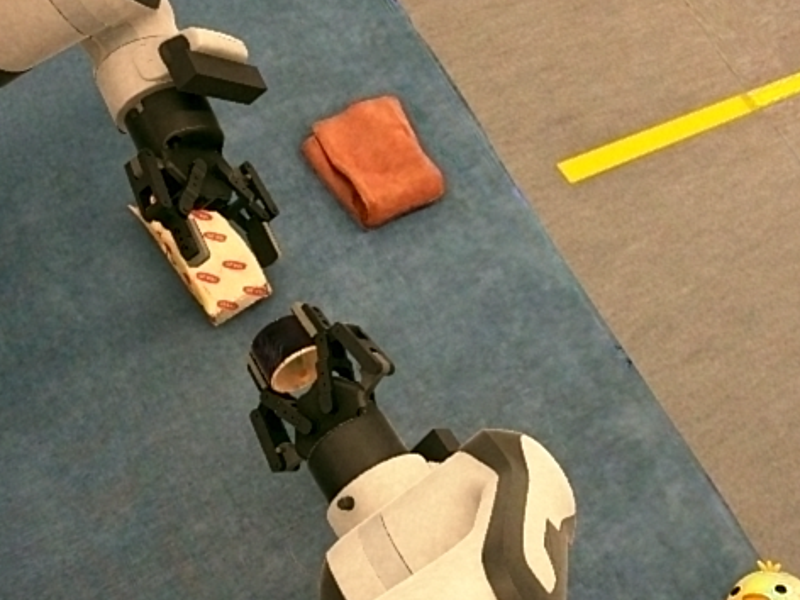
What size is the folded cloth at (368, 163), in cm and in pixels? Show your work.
True size ≈ 12.0 cm
Edges: (330, 186), (415, 137)
Size in pixels = √((415 − 330)² + (186 − 137)²) = 98 px
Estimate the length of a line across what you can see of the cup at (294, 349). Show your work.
True size ≈ 5.0 cm
Edges: (261, 367), (314, 340)
Size in pixels = √((314 − 261)² + (367 − 340)²) = 59 px
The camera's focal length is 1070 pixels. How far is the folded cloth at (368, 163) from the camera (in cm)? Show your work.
Depth = focal length × true size / size in pixels = 1070 × 12.0 / 98 = 131.0 cm
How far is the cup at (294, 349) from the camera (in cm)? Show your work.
Depth = focal length × true size / size in pixels = 1070 × 5.0 / 59 = 90.7 cm
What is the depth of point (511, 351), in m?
1.166
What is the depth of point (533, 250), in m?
1.234
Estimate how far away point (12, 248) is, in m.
1.093
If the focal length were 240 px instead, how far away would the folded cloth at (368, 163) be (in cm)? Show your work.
Depth = focal length × true size / size in pixels = 240 × 12.0 / 98 = 29.4 cm
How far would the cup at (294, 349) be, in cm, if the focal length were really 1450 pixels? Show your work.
Depth = focal length × true size / size in pixels = 1450 × 5.0 / 59 = 122.9 cm
